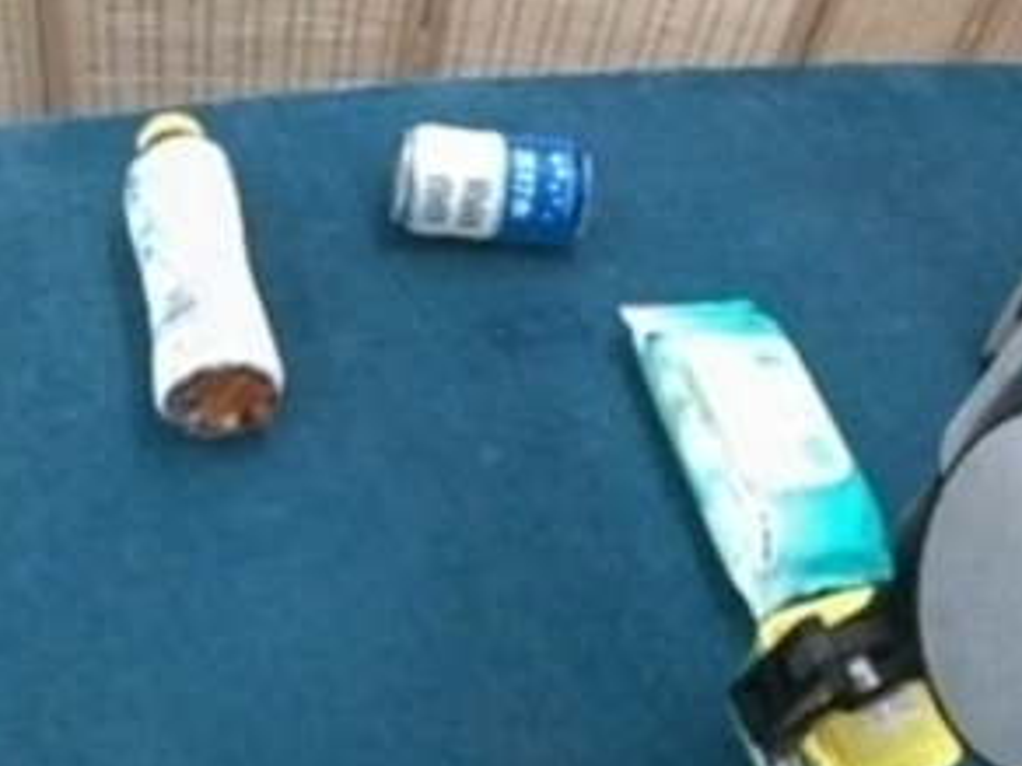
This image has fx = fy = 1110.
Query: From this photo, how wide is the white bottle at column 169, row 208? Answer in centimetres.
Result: 5.5 cm.
